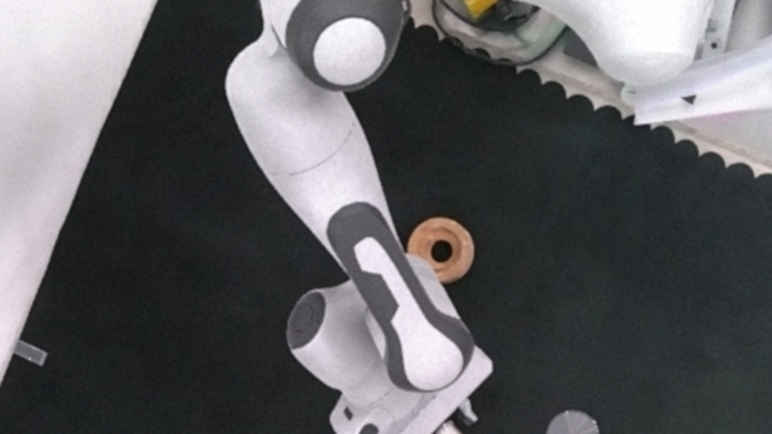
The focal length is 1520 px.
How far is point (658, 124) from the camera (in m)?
1.863
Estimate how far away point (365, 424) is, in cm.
178.3
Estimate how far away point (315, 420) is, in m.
1.953
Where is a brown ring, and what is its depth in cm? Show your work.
Pixel: (460, 260)
Endpoints: (419, 225), (468, 270)
Span in pixels = sqrt((468 - 419)^2 + (270 - 225)^2) = 67 px
True span ≈ 8.3 cm
Depth = focal length * true span / span in pixels = 1520 * 8.3 / 67 = 188.3 cm
